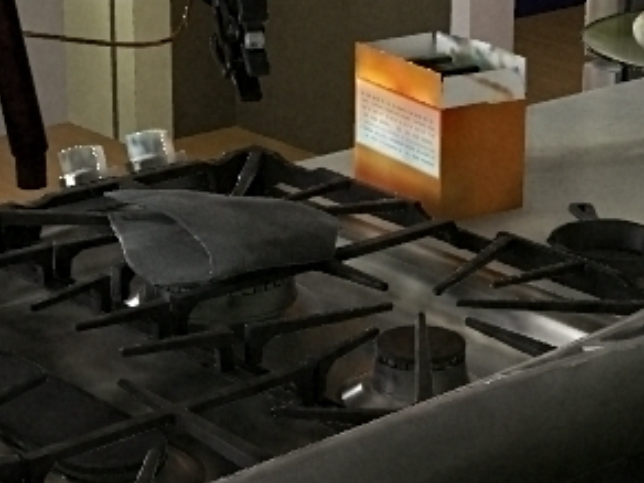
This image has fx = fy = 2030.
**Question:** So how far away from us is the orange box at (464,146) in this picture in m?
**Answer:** 1.69 m

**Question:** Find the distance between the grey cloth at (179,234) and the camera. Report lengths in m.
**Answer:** 1.52 m

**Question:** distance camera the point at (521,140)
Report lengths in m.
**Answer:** 1.72 m

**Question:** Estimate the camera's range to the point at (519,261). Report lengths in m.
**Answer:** 1.54 m

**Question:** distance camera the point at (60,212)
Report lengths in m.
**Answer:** 1.59 m

